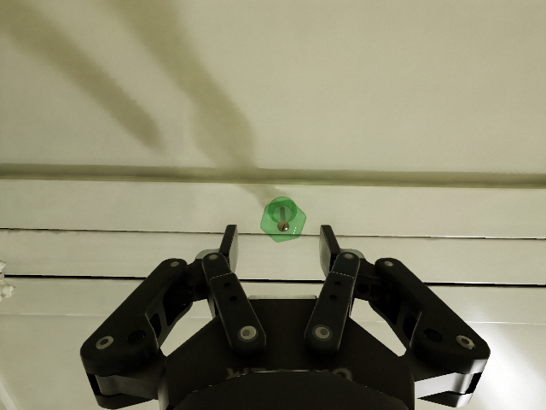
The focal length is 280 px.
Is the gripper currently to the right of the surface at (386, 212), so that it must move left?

No

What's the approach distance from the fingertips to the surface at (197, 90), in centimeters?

2.9cm

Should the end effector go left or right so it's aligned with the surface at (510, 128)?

Right

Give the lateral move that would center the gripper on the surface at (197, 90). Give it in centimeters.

Left: 5.4cm

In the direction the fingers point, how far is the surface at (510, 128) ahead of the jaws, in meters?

0.027m

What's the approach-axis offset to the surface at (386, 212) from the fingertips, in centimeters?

2.2cm

